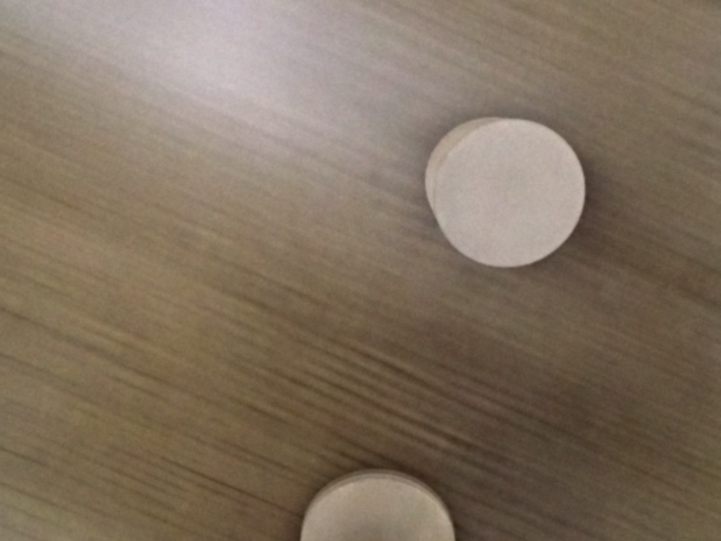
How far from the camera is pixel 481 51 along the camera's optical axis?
5.70 inches

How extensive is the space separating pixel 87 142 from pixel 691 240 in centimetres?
14.7

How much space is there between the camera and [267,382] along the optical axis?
167 mm

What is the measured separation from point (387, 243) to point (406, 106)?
33 millimetres

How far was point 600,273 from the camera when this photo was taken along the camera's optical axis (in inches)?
6.14

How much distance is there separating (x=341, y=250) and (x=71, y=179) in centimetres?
6.8

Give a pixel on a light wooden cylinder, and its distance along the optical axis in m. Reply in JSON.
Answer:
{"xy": [511, 194], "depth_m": 0.122}

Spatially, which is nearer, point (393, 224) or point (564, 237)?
point (564, 237)

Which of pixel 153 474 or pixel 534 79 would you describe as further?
pixel 153 474

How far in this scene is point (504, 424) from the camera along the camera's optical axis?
16.7 cm

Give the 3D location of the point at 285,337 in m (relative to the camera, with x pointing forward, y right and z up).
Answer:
(0.164, -0.019, -0.017)

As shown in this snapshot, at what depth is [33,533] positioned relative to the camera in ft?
0.594

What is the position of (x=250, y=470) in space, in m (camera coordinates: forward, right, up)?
(0.173, -0.030, -0.054)

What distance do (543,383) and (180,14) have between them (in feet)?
0.411

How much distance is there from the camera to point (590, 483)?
170 mm

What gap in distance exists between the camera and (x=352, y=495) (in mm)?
168

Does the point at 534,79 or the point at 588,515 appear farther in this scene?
the point at 588,515

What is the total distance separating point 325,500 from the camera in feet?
0.559
